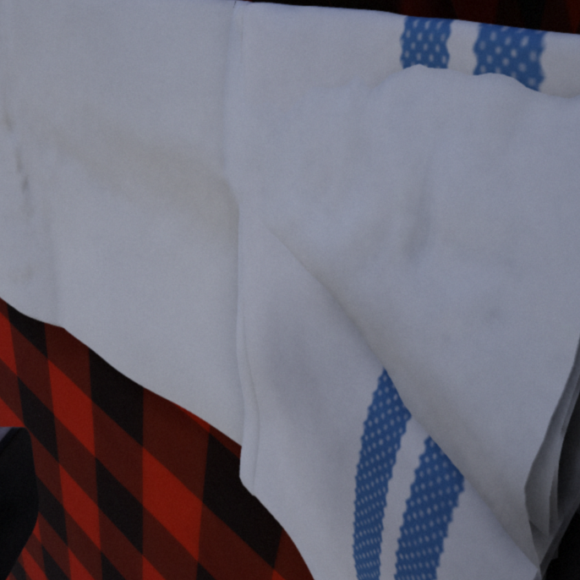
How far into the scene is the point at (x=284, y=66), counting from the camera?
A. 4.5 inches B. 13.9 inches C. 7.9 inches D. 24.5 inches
A.

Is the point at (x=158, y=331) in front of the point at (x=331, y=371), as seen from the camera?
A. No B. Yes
A.

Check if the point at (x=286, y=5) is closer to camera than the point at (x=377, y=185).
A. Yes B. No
B.

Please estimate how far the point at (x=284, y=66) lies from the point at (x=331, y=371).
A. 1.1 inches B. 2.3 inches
B.

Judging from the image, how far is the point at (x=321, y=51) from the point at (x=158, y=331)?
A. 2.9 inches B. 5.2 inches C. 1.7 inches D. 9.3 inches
B.

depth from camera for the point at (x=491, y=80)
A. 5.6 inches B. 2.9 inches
B.

